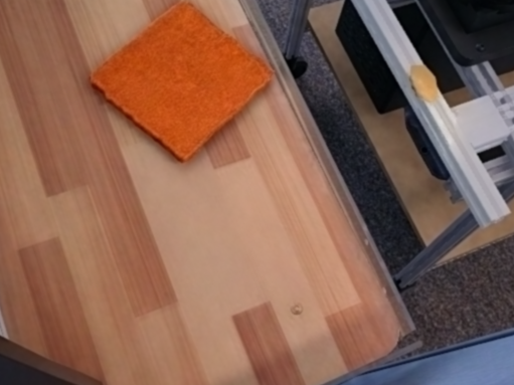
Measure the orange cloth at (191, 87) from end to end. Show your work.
Physical span ~ 10.2 cm
Edges: (138, 34), (226, 122)
Apparent span = sqrt((226 - 138)**2 + (122 - 34)**2) = 124 px
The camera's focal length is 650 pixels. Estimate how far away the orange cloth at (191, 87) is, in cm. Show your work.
Distance from the camera = focal length * physical span / apparent span = 650 * 10.2 / 124 = 53.5 cm
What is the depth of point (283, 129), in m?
0.509
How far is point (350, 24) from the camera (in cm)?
93.4
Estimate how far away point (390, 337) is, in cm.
45.6
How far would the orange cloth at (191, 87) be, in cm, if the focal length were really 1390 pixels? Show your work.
Distance from the camera = focal length * physical span / apparent span = 1390 * 10.2 / 124 = 114.3 cm
